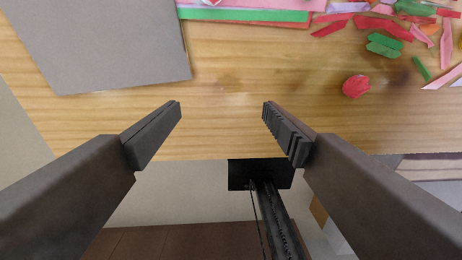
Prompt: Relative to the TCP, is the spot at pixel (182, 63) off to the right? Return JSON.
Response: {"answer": false}

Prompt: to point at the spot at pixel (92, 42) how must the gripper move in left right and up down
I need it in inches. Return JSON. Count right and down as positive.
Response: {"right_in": -10.7, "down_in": -2.5}

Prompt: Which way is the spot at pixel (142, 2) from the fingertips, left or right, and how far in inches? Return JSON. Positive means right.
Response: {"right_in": -6.0}

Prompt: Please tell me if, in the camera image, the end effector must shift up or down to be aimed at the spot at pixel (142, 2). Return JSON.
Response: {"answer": "up"}

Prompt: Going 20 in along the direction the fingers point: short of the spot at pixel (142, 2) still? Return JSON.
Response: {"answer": false}

